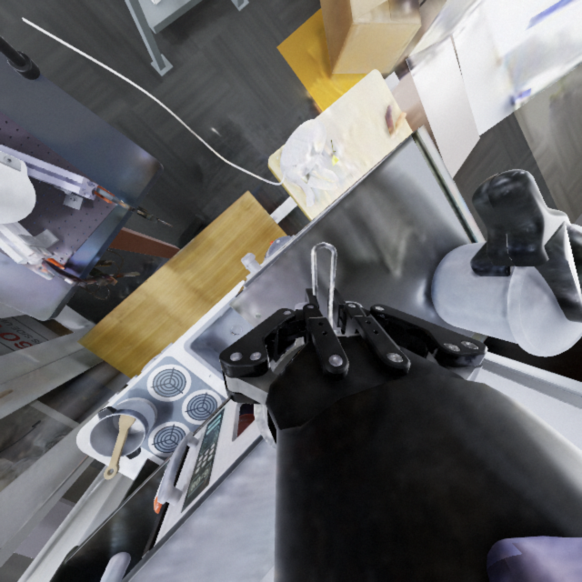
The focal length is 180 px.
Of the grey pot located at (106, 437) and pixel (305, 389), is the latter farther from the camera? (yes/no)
no
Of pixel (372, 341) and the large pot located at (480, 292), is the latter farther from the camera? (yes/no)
yes
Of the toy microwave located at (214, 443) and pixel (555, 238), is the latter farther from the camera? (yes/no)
no
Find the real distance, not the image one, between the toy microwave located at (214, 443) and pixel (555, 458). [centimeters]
Just about 37.7cm.
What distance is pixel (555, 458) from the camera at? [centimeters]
The depth is 2.6cm.
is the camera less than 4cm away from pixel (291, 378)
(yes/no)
no
